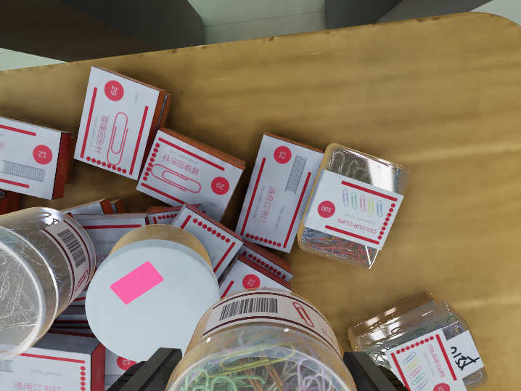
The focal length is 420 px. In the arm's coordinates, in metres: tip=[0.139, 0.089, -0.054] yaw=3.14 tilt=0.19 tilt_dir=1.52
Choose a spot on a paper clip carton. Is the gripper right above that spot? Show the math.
Paper clip carton: pixel (176, 166)
Where the gripper would land: (262, 359)
Error right in the image ≈ -0.053 m
Error up in the image ≈ 0.056 m
Image right, in the arm's axes = (cos(yaw), sin(yaw)) = (cos(3.14), sin(3.14)) = (-1.000, 0.002)
Image up, in the arm's axes = (-sin(yaw), cos(yaw)) = (-0.002, -1.000)
Move = error right × image right + error up × image up = -0.053 × (-1.000, 0.002) + 0.056 × (-0.002, -1.000) = (0.053, -0.056) m
New position = tip + move = (0.139, 0.089) + (0.053, -0.056) = (0.192, 0.033) m
Length of the move = √(0.053² + (-0.056)²) = 0.077 m
Lined up (within 0.02 m)? 0.077 ≥ 0.02, so no
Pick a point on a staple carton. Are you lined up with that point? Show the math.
Staple carton: pixel (280, 203)
Where the gripper would land: (262, 359)
Error right in the image ≈ 0.008 m
Error up in the image ≈ 0.032 m
Image right, in the arm's axes = (cos(yaw), sin(yaw)) = (cos(3.14), sin(3.14)) = (-1.000, 0.002)
Image up, in the arm's axes = (-sin(yaw), cos(yaw)) = (-0.002, -1.000)
Move = error right × image right + error up × image up = 0.008 × (-1.000, 0.002) + 0.032 × (-0.002, -1.000) = (-0.008, -0.032) m
New position = tip + move = (0.139, 0.089) + (-0.008, -0.032) = (0.131, 0.057) m
Length of the move = √((-0.008)² + (-0.032)²) = 0.033 m
Lined up (within 0.02 m)? 0.033 ≥ 0.02, so no
